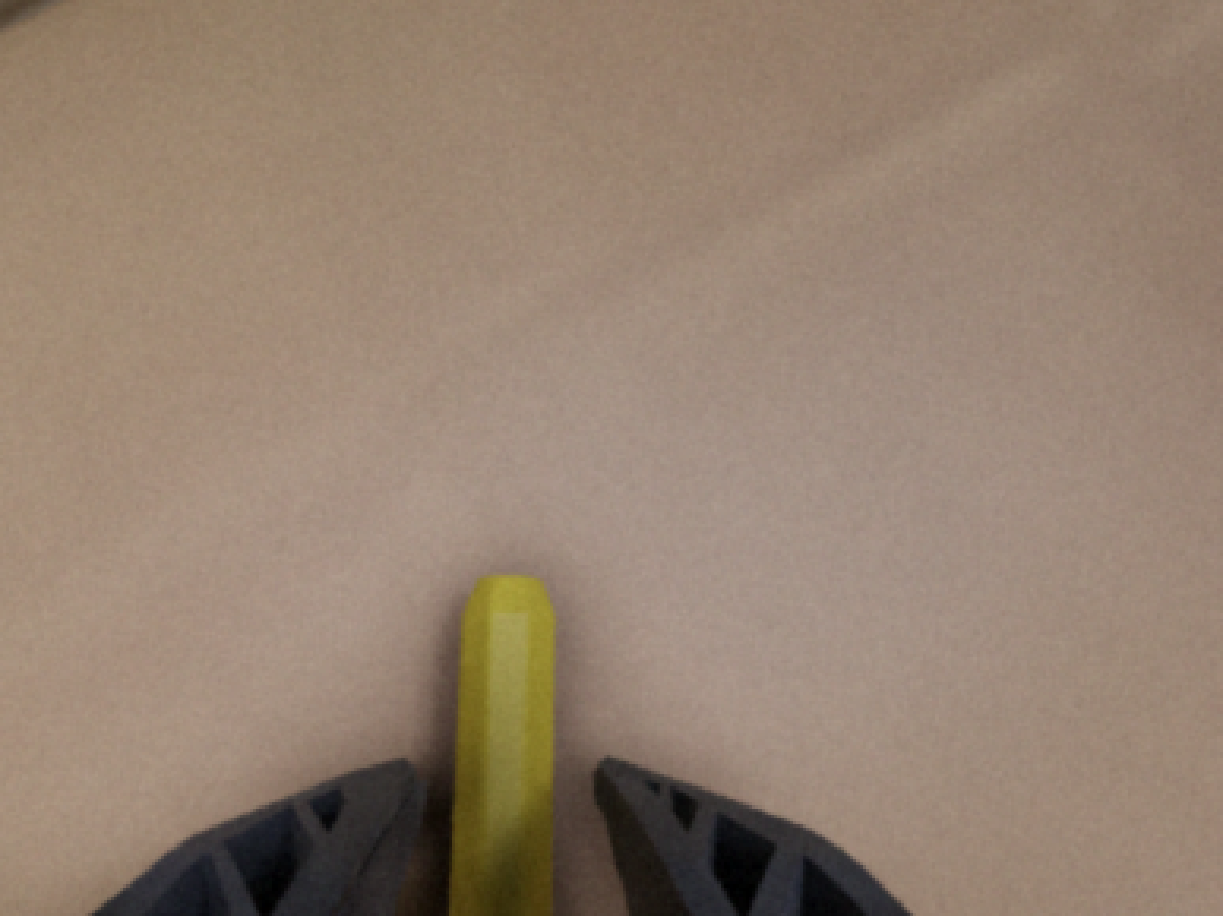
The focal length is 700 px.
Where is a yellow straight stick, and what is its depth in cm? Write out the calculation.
Location: (481, 914)
Opposite edges: (452, 851), (552, 854)
Span in the image = √((552 − 452)² + (854 − 851)²) = 100 px
Real span ≈ 1.7 cm
Distance from the camera = focal length × real span ÷ span in the image = 700 × 1.7 ÷ 100 = 11.9 cm
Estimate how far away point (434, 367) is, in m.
0.15
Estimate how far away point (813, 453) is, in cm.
15.4
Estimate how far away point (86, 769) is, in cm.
13.0
